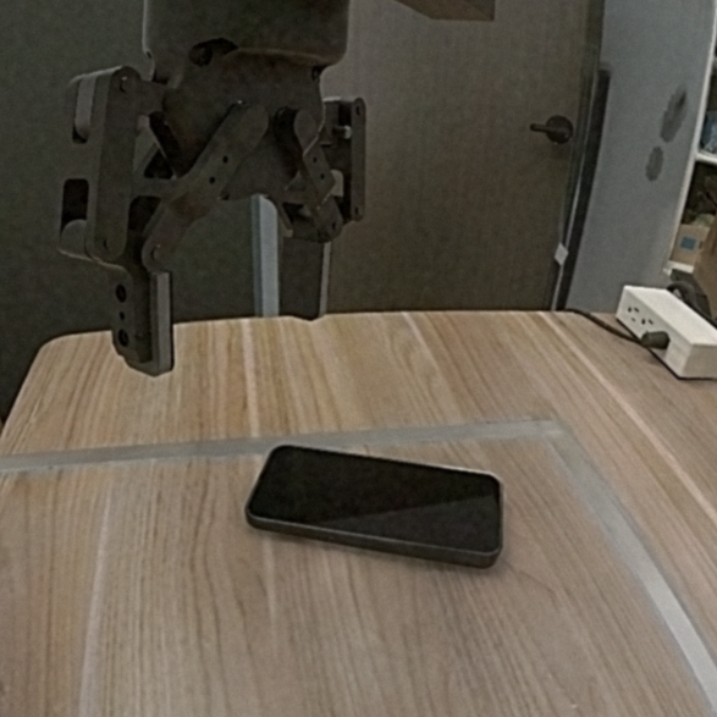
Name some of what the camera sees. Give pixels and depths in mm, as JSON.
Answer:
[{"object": "white power strip box", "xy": [702, 351], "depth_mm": 556}, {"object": "black phone", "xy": [290, 491], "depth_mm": 375}]

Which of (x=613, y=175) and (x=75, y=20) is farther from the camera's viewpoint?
(x=613, y=175)

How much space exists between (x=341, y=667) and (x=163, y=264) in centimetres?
22.0

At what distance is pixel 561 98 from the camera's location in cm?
170.9

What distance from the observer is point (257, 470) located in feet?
1.338

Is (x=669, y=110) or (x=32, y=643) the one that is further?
(x=669, y=110)

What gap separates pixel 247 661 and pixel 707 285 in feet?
5.009

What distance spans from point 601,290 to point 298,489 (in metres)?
1.690

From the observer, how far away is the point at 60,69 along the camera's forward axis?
1.345m

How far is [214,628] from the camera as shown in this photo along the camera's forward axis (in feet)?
0.953

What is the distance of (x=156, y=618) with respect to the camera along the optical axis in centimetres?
29.2

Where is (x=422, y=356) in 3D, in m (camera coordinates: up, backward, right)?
(0.003, -0.566, 0.061)

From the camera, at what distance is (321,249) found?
258mm

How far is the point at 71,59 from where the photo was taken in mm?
1341

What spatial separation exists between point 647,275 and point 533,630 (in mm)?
1550

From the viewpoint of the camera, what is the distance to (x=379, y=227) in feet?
5.963

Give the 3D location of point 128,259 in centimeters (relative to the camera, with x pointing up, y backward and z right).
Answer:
(3.3, -17.5, -7.1)

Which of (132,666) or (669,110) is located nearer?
(132,666)
